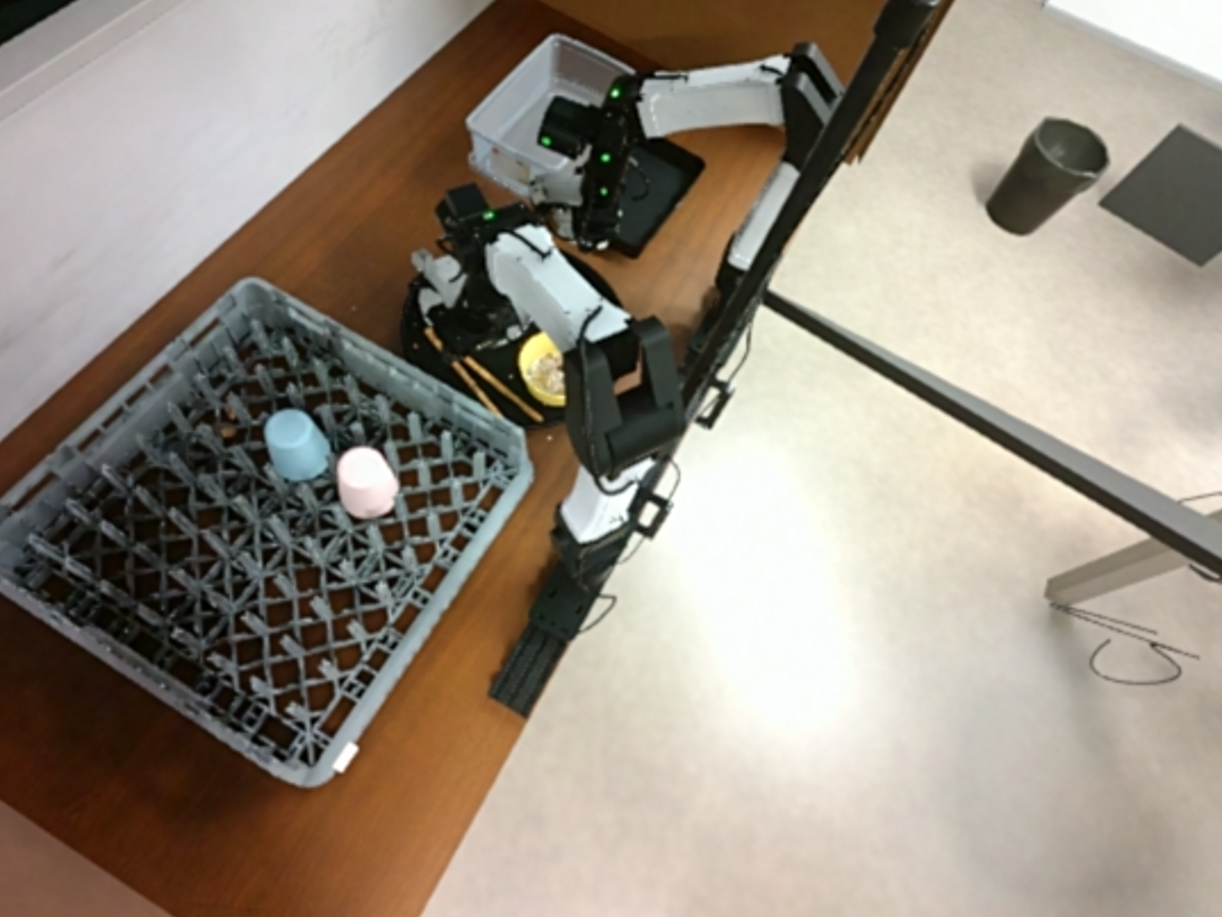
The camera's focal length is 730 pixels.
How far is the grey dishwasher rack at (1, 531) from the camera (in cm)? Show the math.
Real size ≈ 51.3 cm
Edges: (133, 680), (361, 337)
Size in the image = sqrt((361 - 133)^2 + (680 - 337)^2) = 412 px
Depth = focal length * real size / size in the image = 730 * 51.3 / 412 = 90.9 cm
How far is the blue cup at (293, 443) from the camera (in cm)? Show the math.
Real size ≈ 10.1 cm
Edges: (274, 414), (315, 475)
Size in the image = sqrt((315 - 274)^2 + (475 - 414)^2) = 73 px
Depth = focal length * real size / size in the image = 730 * 10.1 / 73 = 101.0 cm
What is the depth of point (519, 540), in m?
1.03
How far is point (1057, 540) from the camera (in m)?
2.02
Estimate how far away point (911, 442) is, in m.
2.10
